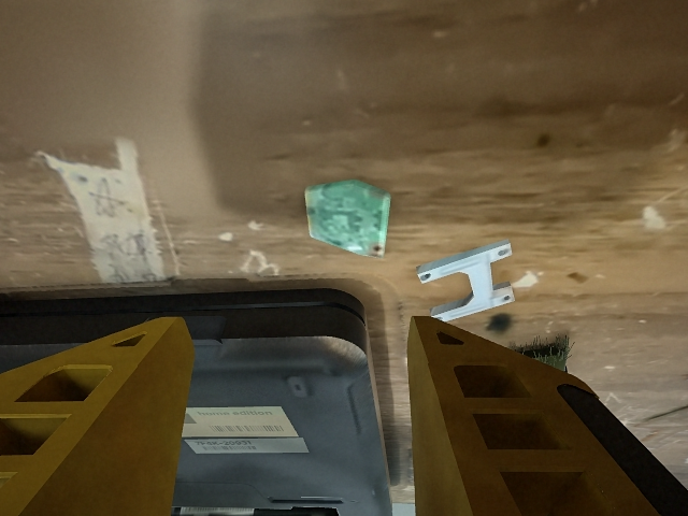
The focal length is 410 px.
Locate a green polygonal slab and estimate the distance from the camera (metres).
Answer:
[339, 213], 0.127 metres

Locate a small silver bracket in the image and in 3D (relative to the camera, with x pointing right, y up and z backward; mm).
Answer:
[482, 298], at (52, -15, -153)

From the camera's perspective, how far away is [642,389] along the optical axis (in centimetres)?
20.1

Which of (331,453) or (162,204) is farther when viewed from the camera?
(331,453)

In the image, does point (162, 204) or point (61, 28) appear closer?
point (61, 28)

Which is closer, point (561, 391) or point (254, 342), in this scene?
point (561, 391)

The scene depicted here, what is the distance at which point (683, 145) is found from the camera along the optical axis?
0.110 meters

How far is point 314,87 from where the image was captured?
0.104 m

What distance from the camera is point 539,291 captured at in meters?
0.154

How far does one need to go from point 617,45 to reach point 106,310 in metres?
0.183

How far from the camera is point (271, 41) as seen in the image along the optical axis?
0.096m

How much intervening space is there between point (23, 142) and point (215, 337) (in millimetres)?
81

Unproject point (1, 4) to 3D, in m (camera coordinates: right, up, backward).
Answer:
(-0.079, 0.058, -0.093)

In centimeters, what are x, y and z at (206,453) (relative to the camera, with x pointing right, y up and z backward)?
(-6.7, -9.5, -19.8)

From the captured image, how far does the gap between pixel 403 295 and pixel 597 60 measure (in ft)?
0.310

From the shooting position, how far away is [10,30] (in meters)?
0.097

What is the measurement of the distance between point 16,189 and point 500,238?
158 mm

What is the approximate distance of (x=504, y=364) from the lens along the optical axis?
0.072 metres

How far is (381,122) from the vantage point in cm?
10.9
